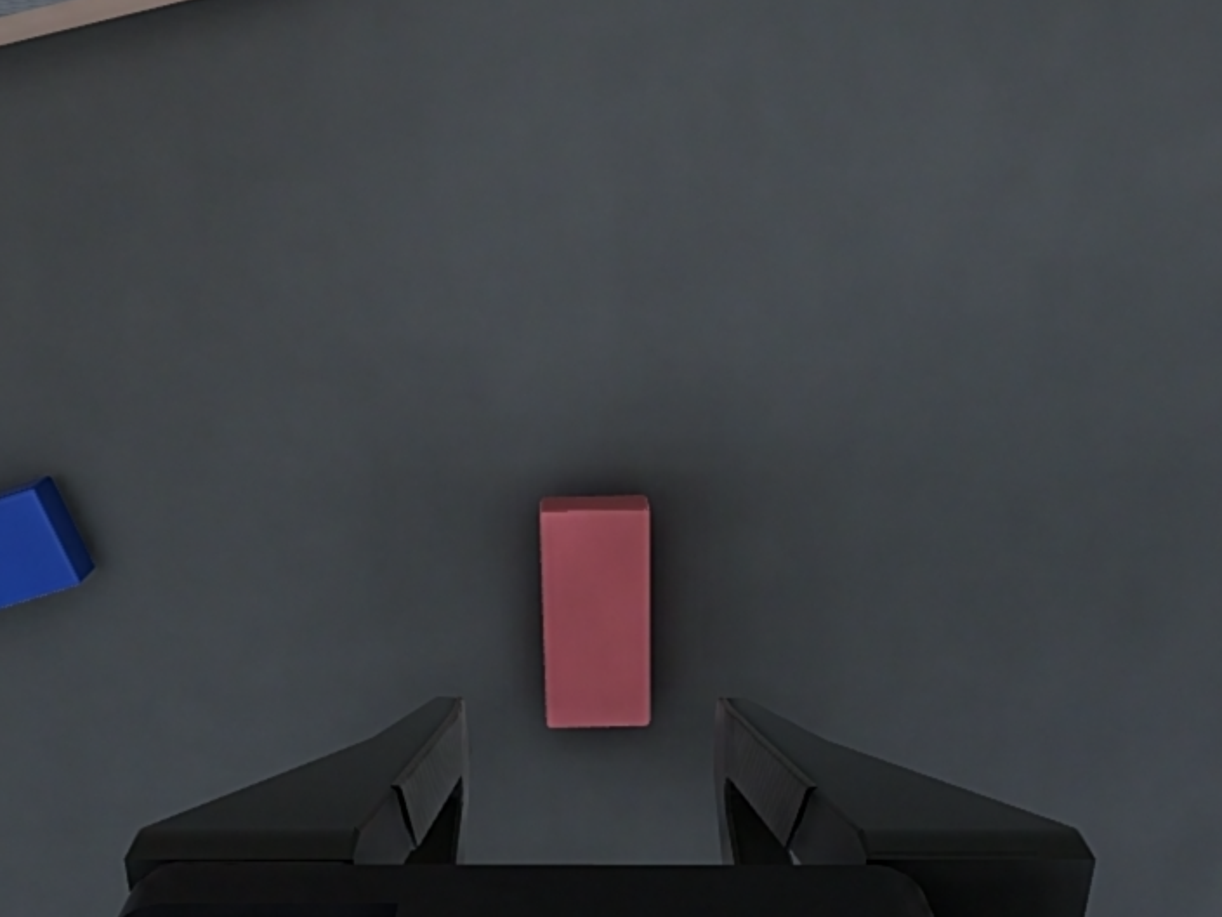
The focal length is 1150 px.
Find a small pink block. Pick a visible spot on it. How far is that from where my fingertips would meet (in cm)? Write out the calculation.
Where the fingertips would meet: at (591, 735), depth ~ 18.2 cm
Small pink block: at (587, 577), depth ~ 20.3 cm
Forward = object depth - fingertip depth = 20.3 - 18.2 = 2.1 cm
Right of the fingertips ~ 0.0 cm
Down from the fingertips ~ -2.3 cm
Straight-line distance = sqrt(forward**2 + right**2 + down**2) = sqrt(2.1**2 + 0.0**2 + (-2.3)**2) = 3.1 cm
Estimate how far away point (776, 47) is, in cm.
18.1
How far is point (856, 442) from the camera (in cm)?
20.3
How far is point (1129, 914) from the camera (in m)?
0.238
